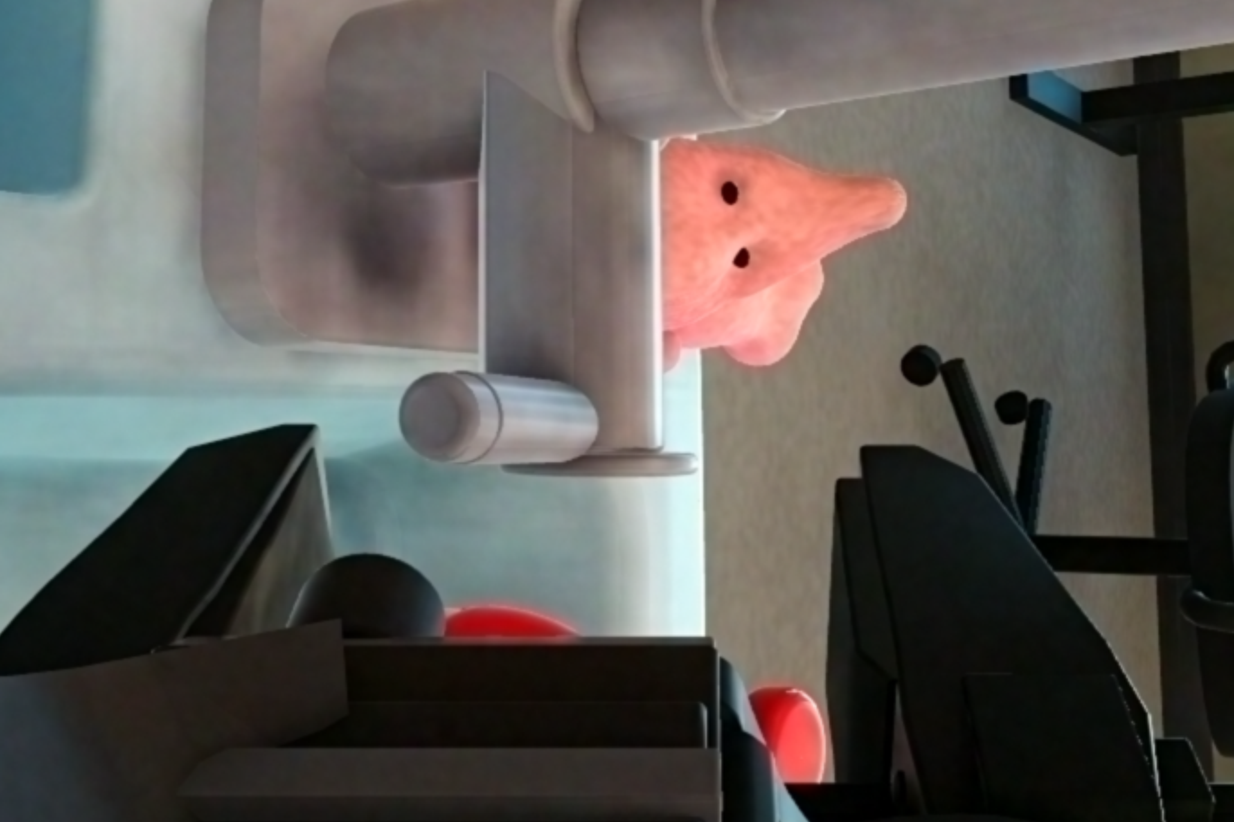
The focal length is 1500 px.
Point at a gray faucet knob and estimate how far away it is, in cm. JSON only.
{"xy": [502, 412], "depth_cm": 15.1}
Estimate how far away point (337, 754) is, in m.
0.053
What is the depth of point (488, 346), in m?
0.178
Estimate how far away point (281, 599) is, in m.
0.122
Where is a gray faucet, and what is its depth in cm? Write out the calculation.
Position in the image: (340, 76)
Edges: (201, 192), (659, 200)
Size in the image = √((659 − 201)² + (200 − 192)²) = 458 px
Actual size ≈ 5.8 cm
Distance = focal length × actual size ÷ size in the image = 1500 × 5.8 ÷ 458 = 19.0 cm
